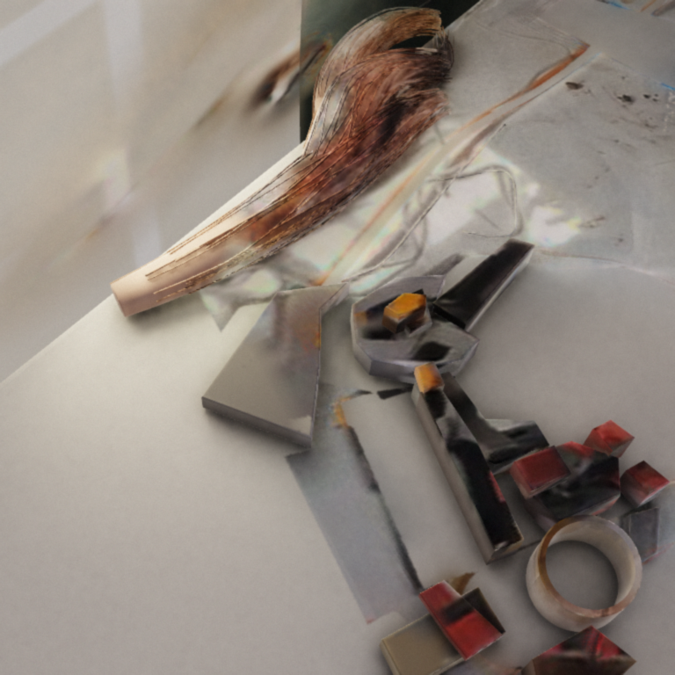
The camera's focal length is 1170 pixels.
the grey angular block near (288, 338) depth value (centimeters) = 89.6
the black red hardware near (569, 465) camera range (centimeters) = 84.7
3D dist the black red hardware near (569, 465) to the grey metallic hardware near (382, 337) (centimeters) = 16.7
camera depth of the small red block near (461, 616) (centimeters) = 79.3
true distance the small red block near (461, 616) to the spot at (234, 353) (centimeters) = 25.8
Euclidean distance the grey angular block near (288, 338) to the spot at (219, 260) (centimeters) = 8.3
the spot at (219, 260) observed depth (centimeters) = 91.2
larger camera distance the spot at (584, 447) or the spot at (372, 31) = spot at (372, 31)
